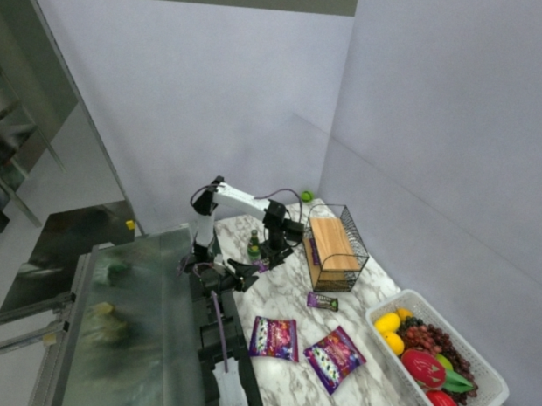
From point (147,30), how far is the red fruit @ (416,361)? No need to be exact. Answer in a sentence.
The straight-line distance between point (147,30) and the red fruit @ (416,361) is 52 inches.

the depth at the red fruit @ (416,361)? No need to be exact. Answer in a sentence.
Measured from the camera, the red fruit @ (416,361) is 26 inches away.

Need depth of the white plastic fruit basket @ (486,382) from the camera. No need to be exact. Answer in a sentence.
Relative to the camera, the white plastic fruit basket @ (486,382) sits at a depth of 27 inches.

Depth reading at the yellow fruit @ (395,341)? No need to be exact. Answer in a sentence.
The depth at the yellow fruit @ (395,341) is 28 inches.

